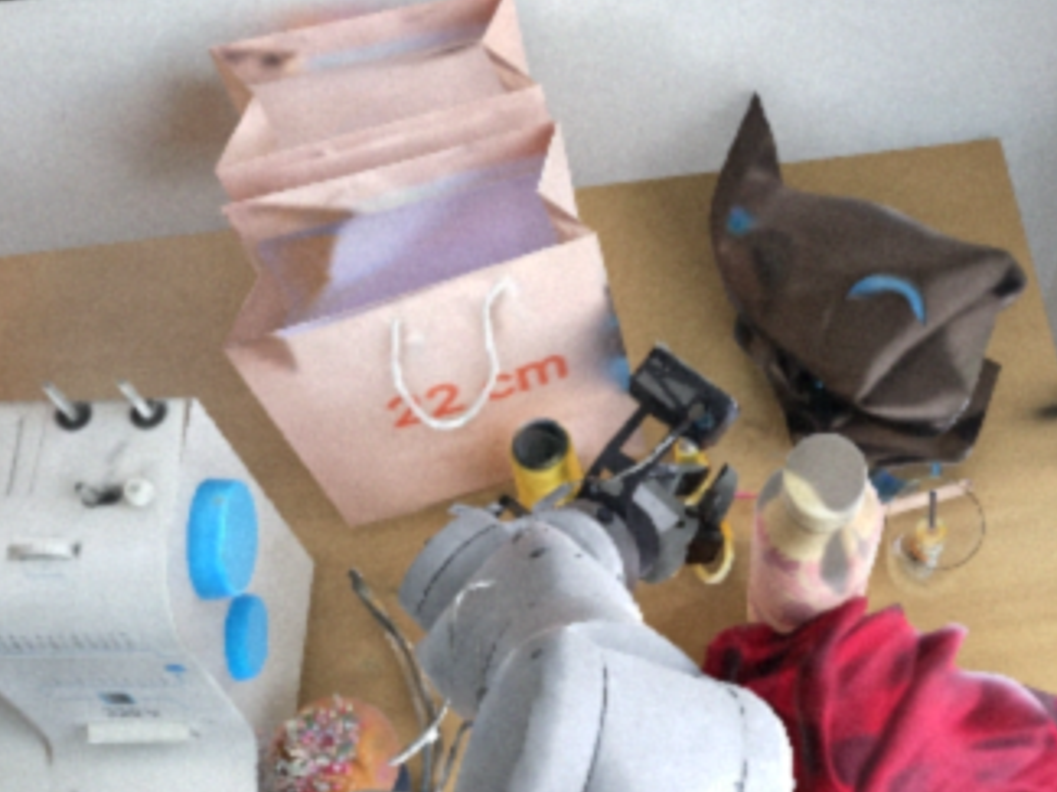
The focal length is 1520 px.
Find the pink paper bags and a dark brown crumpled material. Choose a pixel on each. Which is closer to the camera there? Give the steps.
Pink paper bags: at (370, 272), depth ≈ 96.0 cm
Dark brown crumpled material: at (905, 382), depth ≈ 108.8 cm
Comparison: 96.0 < 108.8
Closer: pink paper bags
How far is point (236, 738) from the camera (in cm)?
96.1
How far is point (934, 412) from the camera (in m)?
1.083
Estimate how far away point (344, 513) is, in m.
1.108
